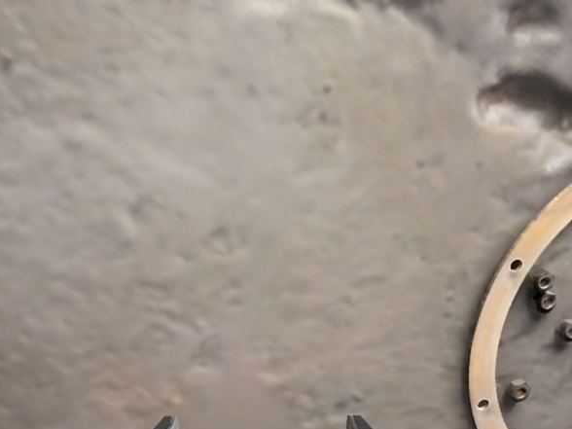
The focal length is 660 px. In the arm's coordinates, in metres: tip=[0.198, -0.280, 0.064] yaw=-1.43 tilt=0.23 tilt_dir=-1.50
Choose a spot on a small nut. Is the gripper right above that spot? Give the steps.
Small nut: at (537, 301)
Where the gripper would land: (202, 278)
Gap right in the picture ≈ 0.107 m
Gap up in the picture ≈ -0.017 m
Picture right, in the arm's axes = (cos(yaw), sin(yaw)) = (cos(-1.43), sin(-1.43)) = (0.140, -0.990)
Picture up, in the arm's axes = (-sin(yaw), cos(yaw)) = (0.990, 0.140)
Move = gap right * picture right + gap up * picture up = 0.107 * (0.140, -0.990) + (-0.017) * (0.990, 0.140) = (-0.002, -0.108) m
Target = tip + move = (0.198, -0.280) + (-0.002, -0.108) = (0.196, -0.388) m
Length of the move = sqrt((-0.002)^2 + (-0.108)^2) = 0.108 m
Lined up (within 0.02 m)? 0.108 >= 0.02, so no
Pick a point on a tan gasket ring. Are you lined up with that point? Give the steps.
Tan gasket ring: at (477, 375)
Where the gripper would land: (202, 278)
Gap right in the picture ≈ 0.088 m
Gap up in the picture ≈ -0.042 m
Picture right, in the arm's axes = (cos(yaw), sin(yaw)) = (cos(-1.43), sin(-1.43)) = (0.140, -0.990)
Picture up, in the arm's axes = (-sin(yaw), cos(yaw)) = (0.990, 0.140)
Move = gap right * picture right + gap up * picture up = 0.088 * (0.140, -0.990) + (-0.042) * (0.990, 0.140) = (-0.029, -0.093) m
Target = tip + move = (0.198, -0.280) + (-0.029, -0.093) = (0.169, -0.373) m
Length of the move = sqrt((-0.029)^2 + (-0.093)^2) = 0.097 m
Lined up (within 0.02 m)? 0.097 >= 0.02, so no
